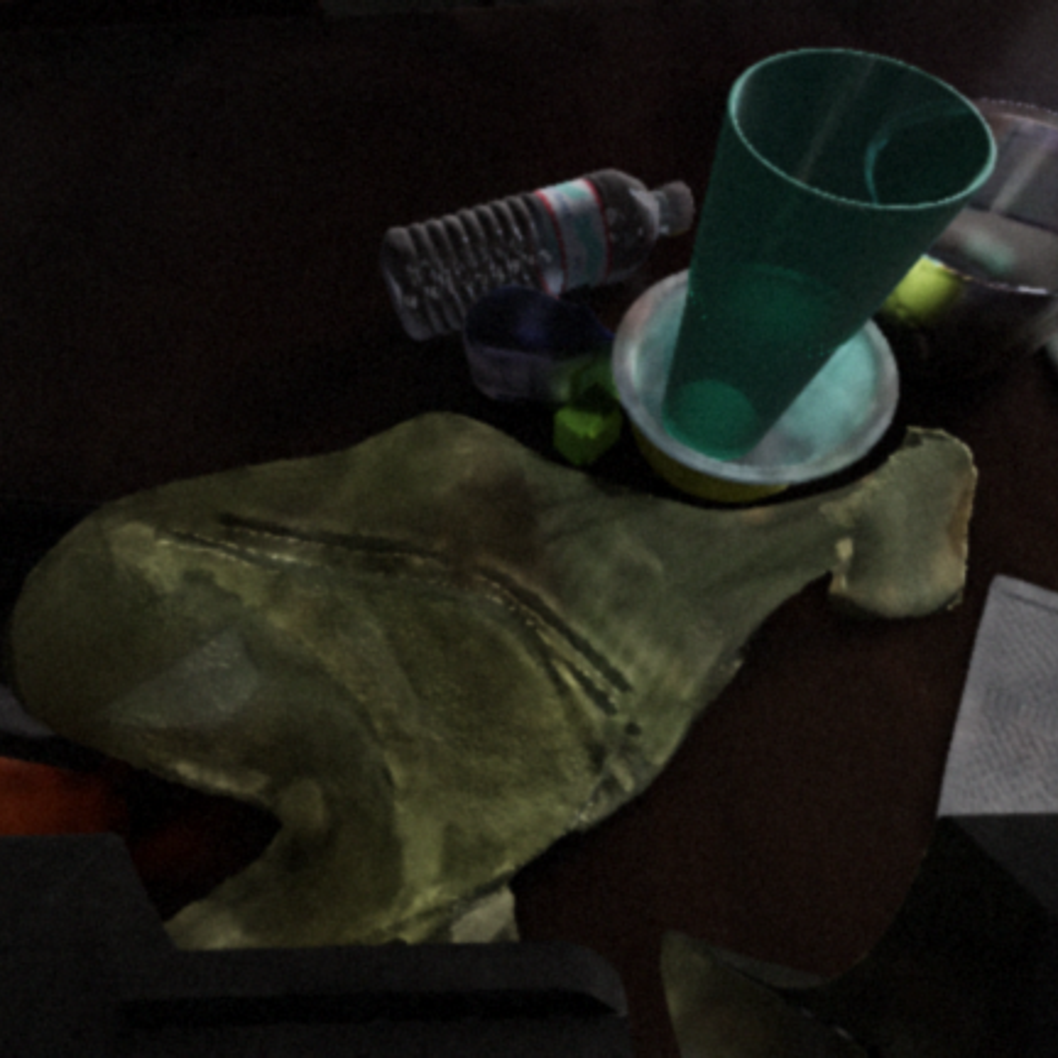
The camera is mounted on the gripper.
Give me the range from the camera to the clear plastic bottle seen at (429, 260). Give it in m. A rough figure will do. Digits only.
0.32
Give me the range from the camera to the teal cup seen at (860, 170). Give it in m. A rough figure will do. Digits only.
0.23
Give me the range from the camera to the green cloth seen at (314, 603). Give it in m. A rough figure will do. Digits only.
0.25
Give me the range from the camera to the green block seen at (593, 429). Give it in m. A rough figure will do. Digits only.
0.31
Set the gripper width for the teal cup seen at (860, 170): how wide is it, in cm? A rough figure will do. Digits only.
8
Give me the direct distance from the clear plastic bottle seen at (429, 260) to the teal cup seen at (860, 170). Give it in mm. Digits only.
209
